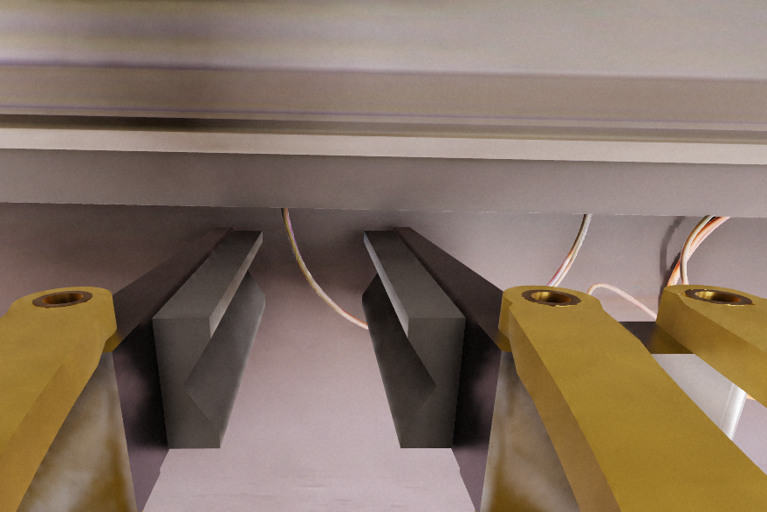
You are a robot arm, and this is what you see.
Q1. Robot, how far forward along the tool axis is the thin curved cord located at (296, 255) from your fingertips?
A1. Roughly 0.6 cm.

